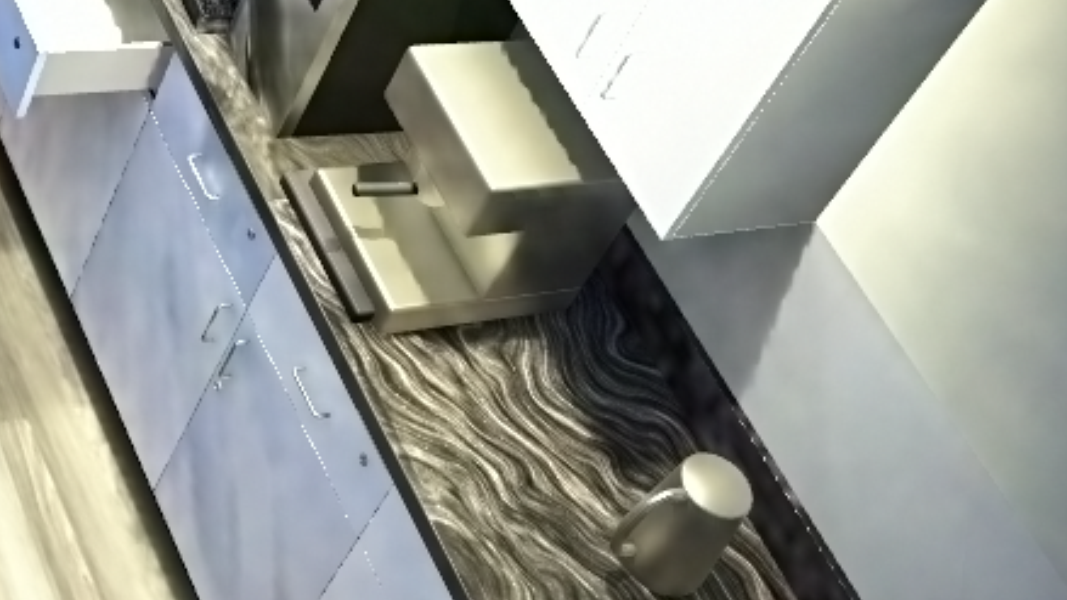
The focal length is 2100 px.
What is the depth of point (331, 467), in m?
3.496
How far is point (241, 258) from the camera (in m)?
3.695
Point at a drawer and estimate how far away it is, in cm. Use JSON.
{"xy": [244, 268], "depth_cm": 369.1}
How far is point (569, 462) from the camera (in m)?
3.430
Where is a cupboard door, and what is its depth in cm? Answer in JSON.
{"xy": [212, 491], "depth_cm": 387.0}
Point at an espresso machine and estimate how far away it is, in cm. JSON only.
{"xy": [509, 171], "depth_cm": 329.1}
